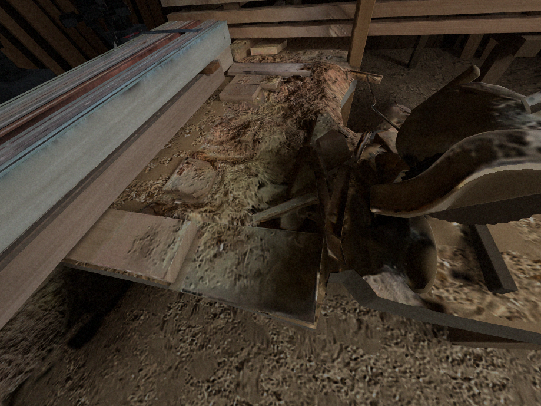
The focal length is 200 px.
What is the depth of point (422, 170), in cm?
32.2
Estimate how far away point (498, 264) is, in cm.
32.8
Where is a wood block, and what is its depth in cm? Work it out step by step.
Pixel: (146, 254)
Edges: (124, 270), (138, 212)
Size in pixels = sqrt((138 - 124)^2 + (270 - 212)^2) = 60 px
Actual size: about 13.4 cm
Depth = focal length * actual size / size in pixels = 200 * 13.4 / 60 = 44.7 cm
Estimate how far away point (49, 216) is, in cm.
40.3
